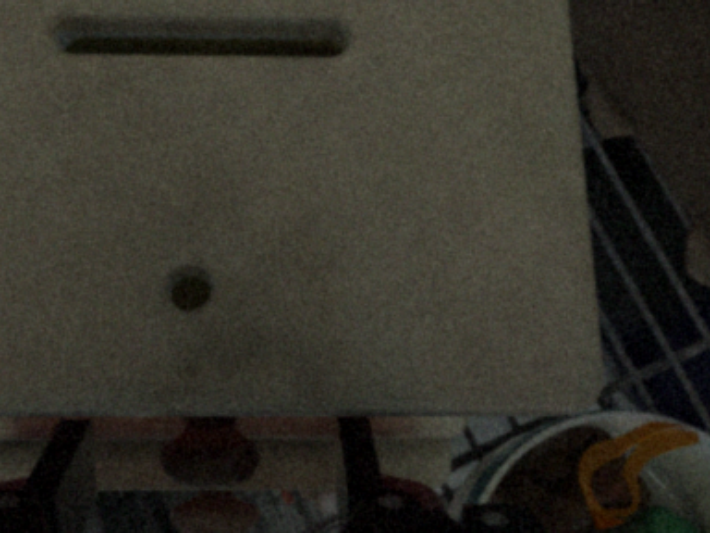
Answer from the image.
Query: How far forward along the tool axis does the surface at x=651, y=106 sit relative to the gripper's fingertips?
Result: About 20.8 centimetres.
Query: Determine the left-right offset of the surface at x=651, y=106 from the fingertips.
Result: Right: 19.0 centimetres.
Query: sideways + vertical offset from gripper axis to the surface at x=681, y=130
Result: Right: 20.1 centimetres; up: 5.7 centimetres.
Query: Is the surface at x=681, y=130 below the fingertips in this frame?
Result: No.
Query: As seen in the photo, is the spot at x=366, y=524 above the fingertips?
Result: No.
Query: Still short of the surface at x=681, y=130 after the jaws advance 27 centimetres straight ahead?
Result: No.
